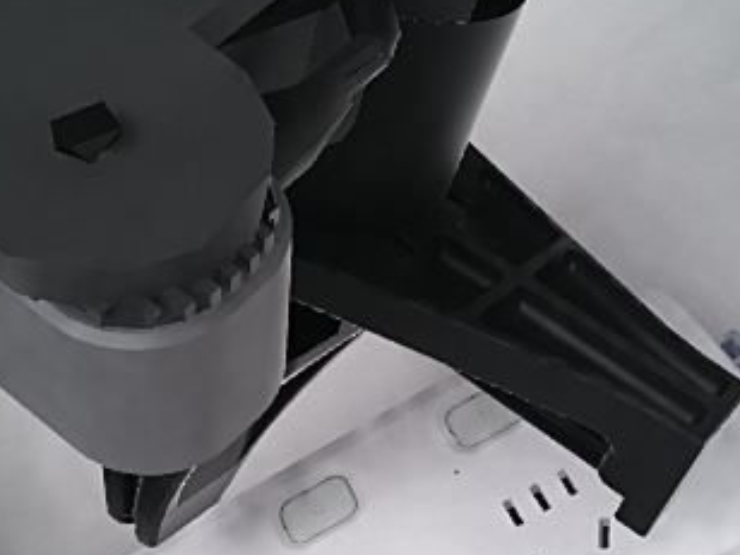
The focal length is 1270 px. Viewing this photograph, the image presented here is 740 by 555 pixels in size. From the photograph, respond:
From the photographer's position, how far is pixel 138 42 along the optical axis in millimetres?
115

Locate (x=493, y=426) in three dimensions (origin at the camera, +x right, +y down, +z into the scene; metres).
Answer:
(0.027, 0.032, 0.274)

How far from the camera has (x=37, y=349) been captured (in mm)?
110

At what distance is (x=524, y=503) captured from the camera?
259mm

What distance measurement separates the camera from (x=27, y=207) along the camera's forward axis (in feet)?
0.34

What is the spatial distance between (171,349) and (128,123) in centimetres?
2.0

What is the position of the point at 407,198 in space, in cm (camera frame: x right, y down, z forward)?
(0.5, -1.1, 18.5)

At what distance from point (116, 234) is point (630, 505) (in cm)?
10.2

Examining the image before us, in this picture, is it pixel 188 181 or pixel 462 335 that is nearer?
pixel 188 181

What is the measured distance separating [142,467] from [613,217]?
236mm

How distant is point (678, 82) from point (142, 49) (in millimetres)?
269

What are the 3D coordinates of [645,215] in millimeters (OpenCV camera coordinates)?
(72, -16, 334)

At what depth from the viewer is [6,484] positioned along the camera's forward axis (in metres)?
0.35

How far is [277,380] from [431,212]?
0.07m

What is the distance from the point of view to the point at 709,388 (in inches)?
7.26

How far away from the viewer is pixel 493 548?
25.5 cm

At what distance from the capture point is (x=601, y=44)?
1.242ft

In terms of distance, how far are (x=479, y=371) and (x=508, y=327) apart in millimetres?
11

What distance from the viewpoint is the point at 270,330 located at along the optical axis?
115 millimetres
